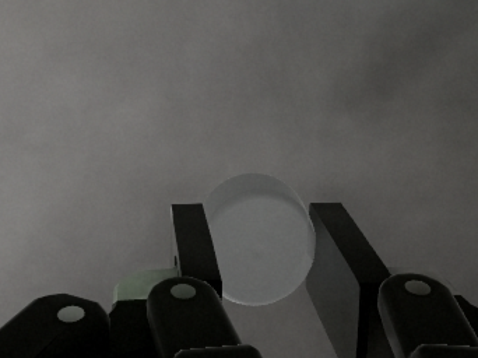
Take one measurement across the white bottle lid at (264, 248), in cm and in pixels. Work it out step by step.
True span ≈ 2.9 cm
Edges: (249, 173), (276, 300)
Span in pixels = √((276 - 249)² + (300 - 173)²) = 130 px
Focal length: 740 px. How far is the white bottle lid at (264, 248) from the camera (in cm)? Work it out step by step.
Depth = focal length · true span / span in pixels = 740 · 2.9 / 130 = 16.5 cm
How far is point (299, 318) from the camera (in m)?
0.215
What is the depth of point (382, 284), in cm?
12.6
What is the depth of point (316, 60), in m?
0.194
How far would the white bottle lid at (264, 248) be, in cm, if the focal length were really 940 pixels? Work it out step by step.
Depth = focal length · true span / span in pixels = 940 · 2.9 / 130 = 21.0 cm
